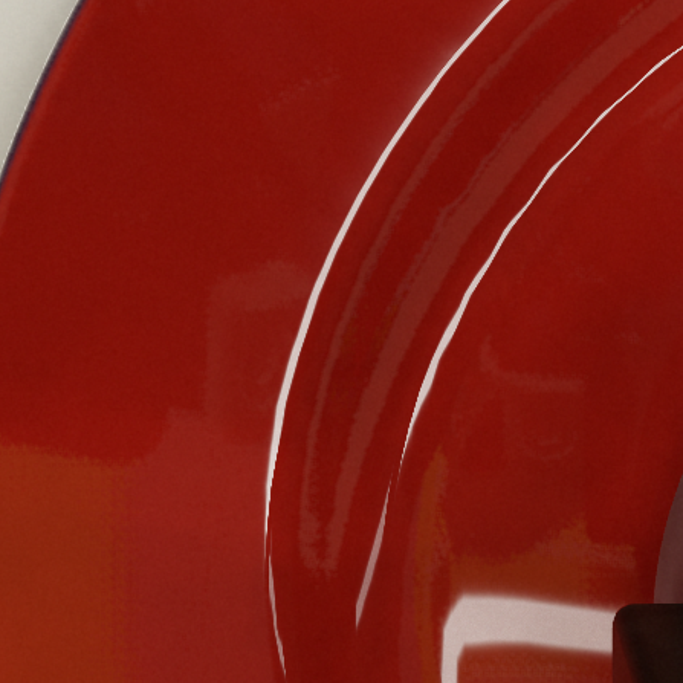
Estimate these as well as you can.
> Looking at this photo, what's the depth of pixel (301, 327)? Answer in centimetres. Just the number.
18.2
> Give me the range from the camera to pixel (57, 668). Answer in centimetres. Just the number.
18.6
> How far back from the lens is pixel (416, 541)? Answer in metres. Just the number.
0.200
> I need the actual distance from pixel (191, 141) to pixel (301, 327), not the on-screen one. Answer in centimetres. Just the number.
2.4
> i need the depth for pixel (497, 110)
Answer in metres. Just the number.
0.181
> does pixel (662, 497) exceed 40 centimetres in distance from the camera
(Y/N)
N
